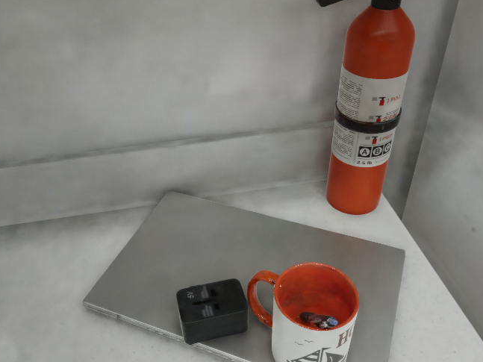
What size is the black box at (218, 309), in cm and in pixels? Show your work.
Real size ≈ 7.7 cm
Opposite edges: (179, 317), (247, 304)
Apparent size = √((247 − 179)² + (317 − 304)²) = 69 px
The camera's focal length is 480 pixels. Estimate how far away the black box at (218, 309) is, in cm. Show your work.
Depth = focal length × real size ÷ apparent size = 480 × 7.7 ÷ 69 = 53.6 cm
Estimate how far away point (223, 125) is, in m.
0.72
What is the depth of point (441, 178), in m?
0.71
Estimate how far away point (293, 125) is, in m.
0.74
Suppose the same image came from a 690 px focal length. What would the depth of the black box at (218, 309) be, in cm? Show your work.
Depth = focal length × real size ÷ apparent size = 690 × 7.7 ÷ 69 = 77.0 cm
